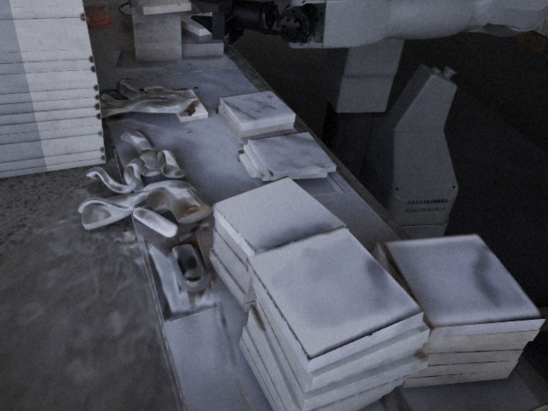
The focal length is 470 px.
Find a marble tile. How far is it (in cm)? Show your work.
Location: (169, 4)
Edge pixels: (133, 5), (188, 0)
Span in the image = √((188 - 133)² + (5 - 0)²) = 55 px
Actual span ≈ 11.2 cm
Depth = focal length × actual span / span in the image = 470 × 11.2 / 55 = 95.7 cm
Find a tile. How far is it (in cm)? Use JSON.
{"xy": [339, 298], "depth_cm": 36.1}
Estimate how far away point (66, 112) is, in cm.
67.5
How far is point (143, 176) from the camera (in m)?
0.689
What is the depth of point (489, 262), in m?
0.442
